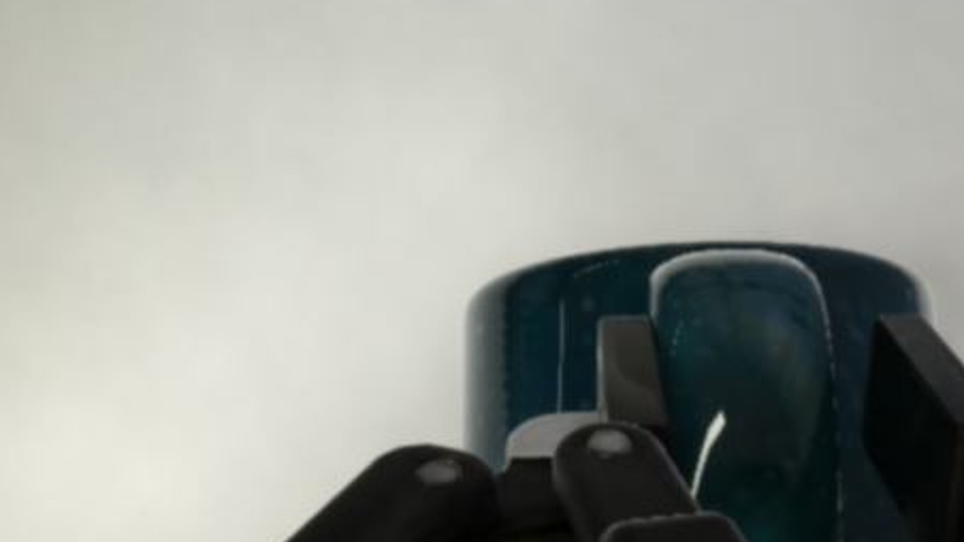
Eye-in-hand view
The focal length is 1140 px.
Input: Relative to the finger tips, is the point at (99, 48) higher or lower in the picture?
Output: Higher
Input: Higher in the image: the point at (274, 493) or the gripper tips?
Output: The gripper tips
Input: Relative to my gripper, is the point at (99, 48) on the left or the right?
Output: Left
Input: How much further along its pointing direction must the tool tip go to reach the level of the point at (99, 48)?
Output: 5.8 inches
